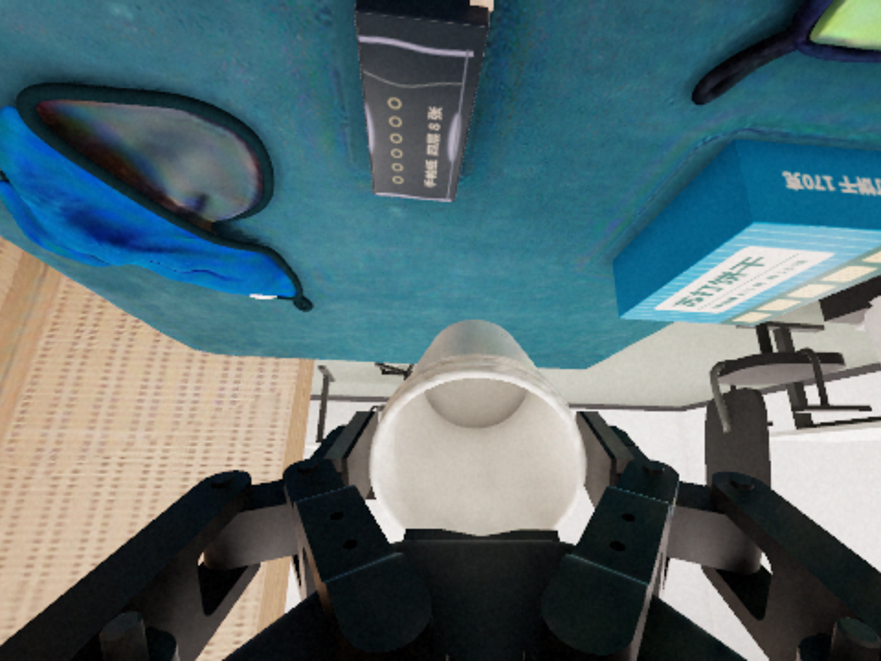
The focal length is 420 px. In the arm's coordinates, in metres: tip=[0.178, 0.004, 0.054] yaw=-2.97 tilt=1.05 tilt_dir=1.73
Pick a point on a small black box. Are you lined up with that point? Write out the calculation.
Small black box: at (437, 52)
Spot straight below the gripper: (476, 346)
Offset right in the image ≈ -0.016 m
Offset up in the image ≈ 0.028 m
Image right, in the arm's axes = (cos(yaw), sin(yaw)) = (cos(-2.97), sin(-2.97)) = (-0.985, -0.171)
Image up, in the arm's axes = (-sin(yaw), cos(yaw)) = (0.171, -0.985)
Move = offset right * image right + offset up * image up = -0.016 * (-0.985, -0.171) + 0.028 * (0.171, -0.985) = (0.021, -0.025) m
New position = tip + move = (0.178, 0.004) + (0.021, -0.025) = (0.199, -0.021) m
Distance to move = sqrt(0.021^2 + (-0.025)^2) = 0.033 m
Lined up (within 0.02 m)? 0.033 >= 0.02, so no
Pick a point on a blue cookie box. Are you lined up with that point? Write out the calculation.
Blue cookie box: at (751, 204)
Spot straight below the gripper: (476, 346)
Offset right in the image ≈ 0.153 m
Offset up in the image ≈ -0.048 m (measured parallel to the ground, though from here the point appears above the landing spot)
Image right, in the arm's axes = (cos(yaw), sin(yaw)) = (cos(-2.97), sin(-2.97)) = (-0.985, -0.171)
Image up, in the arm's axes = (-sin(yaw), cos(yaw)) = (0.171, -0.985)
Move = offset right * image right + offset up * image up = 0.153 * (-0.985, -0.171) + (-0.048) * (0.171, -0.985) = (-0.159, 0.021) m
New position = tip + move = (0.178, 0.004) + (-0.159, 0.021) = (0.019, 0.025) m
Distance to move = sqrt((-0.159)^2 + 0.021^2) = 0.160 m
Lined up (within 0.02 m)? 0.160 >= 0.02, so no
